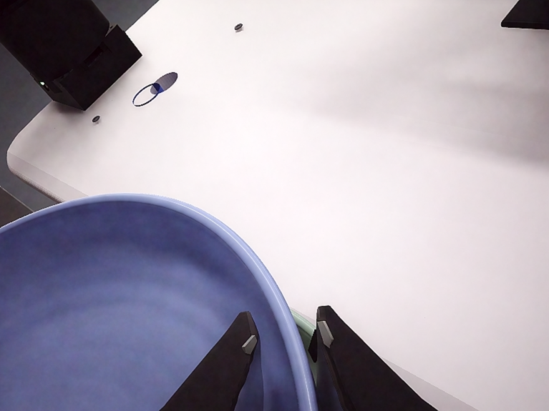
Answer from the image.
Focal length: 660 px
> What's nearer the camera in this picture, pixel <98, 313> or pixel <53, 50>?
pixel <98, 313>
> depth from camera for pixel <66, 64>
41.0 centimetres
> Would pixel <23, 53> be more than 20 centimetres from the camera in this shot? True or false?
true
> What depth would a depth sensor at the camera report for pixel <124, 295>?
18.4 centimetres
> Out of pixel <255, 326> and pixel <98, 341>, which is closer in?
pixel <255, 326>
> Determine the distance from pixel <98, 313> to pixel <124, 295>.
1.1 centimetres
